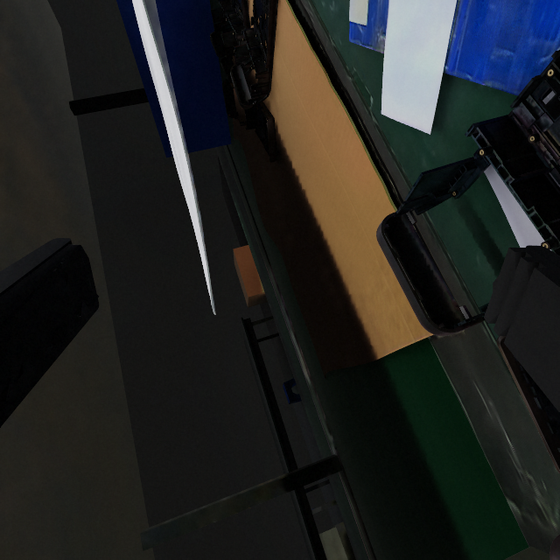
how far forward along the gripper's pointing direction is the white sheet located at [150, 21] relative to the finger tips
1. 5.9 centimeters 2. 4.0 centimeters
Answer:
1.
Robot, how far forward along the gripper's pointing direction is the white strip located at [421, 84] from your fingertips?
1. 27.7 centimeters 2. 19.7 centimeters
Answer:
2.
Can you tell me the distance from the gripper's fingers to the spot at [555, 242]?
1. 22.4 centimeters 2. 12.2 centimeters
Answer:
2.
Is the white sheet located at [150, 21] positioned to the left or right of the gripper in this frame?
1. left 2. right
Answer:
1.
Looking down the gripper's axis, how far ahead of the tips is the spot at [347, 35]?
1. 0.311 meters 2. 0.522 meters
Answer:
1.
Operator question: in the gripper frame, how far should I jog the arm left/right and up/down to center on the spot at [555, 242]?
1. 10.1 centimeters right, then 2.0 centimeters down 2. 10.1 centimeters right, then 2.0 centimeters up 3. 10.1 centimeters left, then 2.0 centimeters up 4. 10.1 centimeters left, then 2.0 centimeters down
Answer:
1.
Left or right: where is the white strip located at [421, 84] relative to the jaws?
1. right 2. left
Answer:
1.
